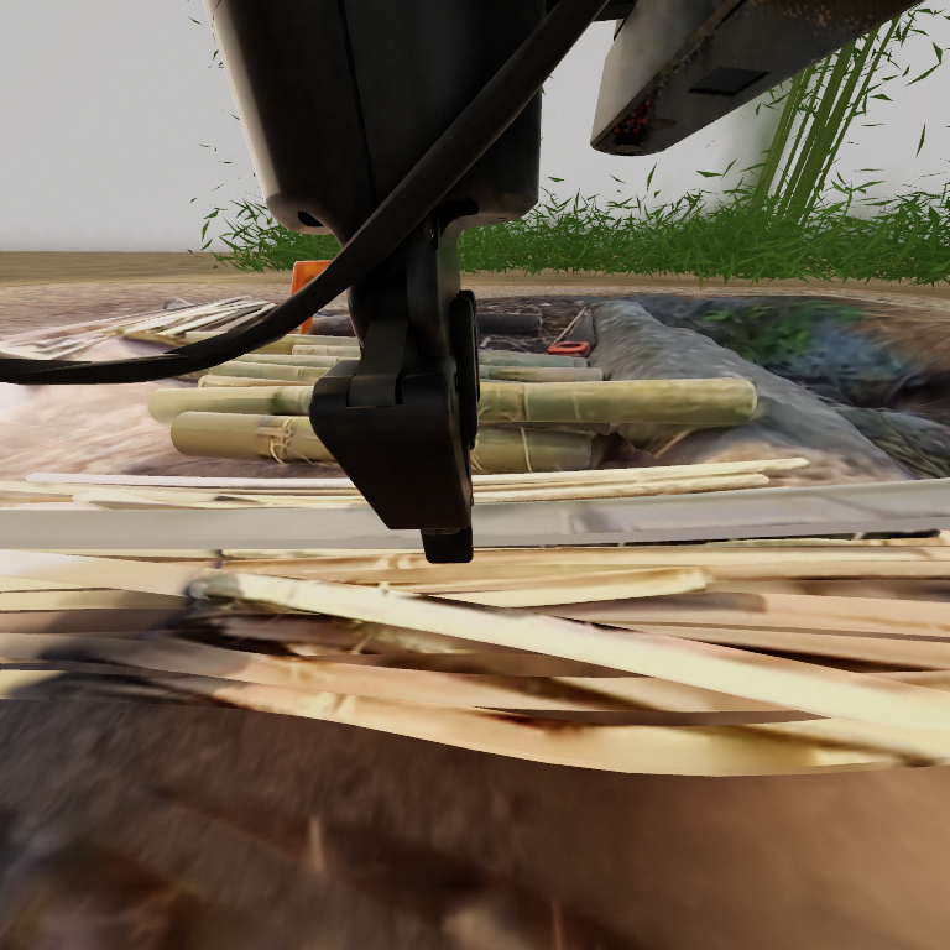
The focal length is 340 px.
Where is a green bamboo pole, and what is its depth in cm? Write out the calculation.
Position in the image: (531, 397)
Edge pixels: (617, 380), (617, 422)
Apparent span = 422 − 380 = 42 px
Actual span ≈ 6.3 cm
Distance from the camera = focal length × actual span / apparent span = 340 × 6.3 / 42 = 51.0 cm
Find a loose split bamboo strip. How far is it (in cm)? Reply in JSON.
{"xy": [448, 683], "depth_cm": 21.2}
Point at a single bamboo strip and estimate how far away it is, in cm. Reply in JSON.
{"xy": [777, 520], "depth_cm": 14.5}
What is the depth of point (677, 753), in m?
0.169
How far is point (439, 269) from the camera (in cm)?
8.2
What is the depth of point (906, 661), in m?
0.201
